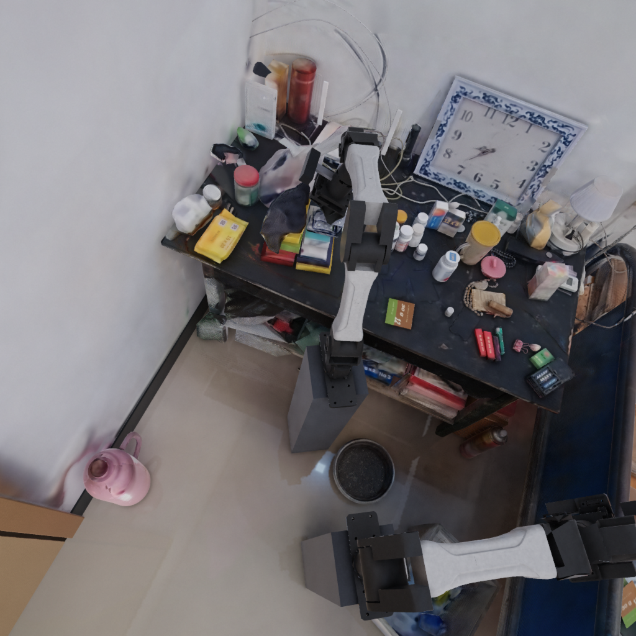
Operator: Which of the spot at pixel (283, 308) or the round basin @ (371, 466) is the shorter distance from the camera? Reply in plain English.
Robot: The spot at pixel (283, 308) sits closer.
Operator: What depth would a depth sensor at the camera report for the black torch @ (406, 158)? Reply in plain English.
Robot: I'd say 151 centimeters.
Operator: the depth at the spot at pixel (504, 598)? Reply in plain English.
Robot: Estimated at 122 centimeters.
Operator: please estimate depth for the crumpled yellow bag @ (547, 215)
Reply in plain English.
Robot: 139 centimeters.
